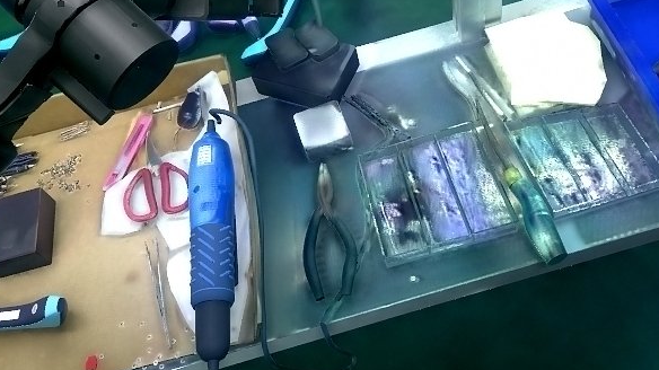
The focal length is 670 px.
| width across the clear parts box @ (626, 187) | 4.9 in |
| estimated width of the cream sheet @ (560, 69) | 4.3 in |
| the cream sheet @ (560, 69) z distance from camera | 29.4 in |
